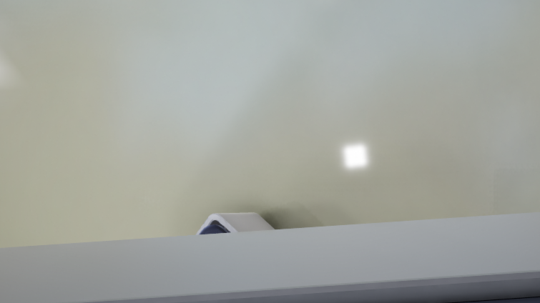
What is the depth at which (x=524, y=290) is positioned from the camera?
59 millimetres

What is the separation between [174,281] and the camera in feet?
0.21

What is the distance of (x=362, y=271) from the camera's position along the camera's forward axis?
0.06 m

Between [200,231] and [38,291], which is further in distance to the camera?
[200,231]

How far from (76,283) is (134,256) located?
0.041ft

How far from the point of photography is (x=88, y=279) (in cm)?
6.9

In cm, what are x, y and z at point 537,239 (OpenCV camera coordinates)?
(2.6, 0.8, 7.3)

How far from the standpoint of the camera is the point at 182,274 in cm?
6.8

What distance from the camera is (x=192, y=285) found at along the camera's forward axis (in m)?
0.06

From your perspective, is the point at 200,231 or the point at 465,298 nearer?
the point at 465,298

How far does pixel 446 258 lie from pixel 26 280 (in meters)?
0.04

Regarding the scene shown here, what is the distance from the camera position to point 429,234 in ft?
0.26

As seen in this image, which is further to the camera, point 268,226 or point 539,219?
point 268,226

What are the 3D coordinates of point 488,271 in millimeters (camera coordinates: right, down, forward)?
(17, 9, 60)

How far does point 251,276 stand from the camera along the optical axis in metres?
0.07

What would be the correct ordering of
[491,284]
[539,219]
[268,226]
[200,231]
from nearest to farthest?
1. [491,284]
2. [539,219]
3. [200,231]
4. [268,226]

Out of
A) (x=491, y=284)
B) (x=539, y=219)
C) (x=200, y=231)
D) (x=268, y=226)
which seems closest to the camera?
(x=491, y=284)

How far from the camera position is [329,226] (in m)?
0.09

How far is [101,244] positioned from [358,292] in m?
0.04

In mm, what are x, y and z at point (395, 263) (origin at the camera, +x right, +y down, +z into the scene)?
(11, 10, 66)
